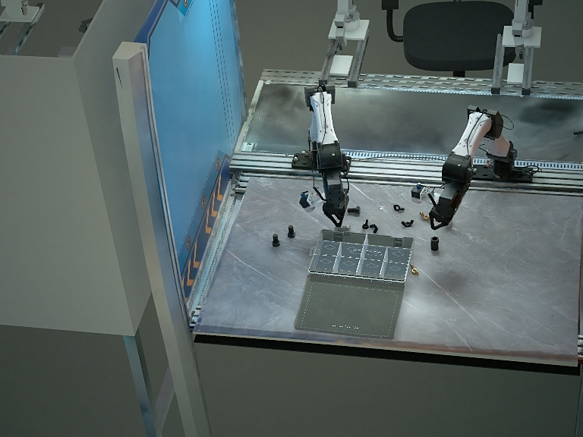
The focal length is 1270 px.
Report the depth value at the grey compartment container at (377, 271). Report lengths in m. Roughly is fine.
3.9 meters
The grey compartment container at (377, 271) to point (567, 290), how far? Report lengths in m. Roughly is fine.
0.6 meters
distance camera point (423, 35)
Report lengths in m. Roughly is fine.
5.4 meters
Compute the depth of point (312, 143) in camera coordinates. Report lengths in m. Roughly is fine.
4.2 meters
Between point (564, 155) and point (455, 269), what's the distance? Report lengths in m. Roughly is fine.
0.7 meters
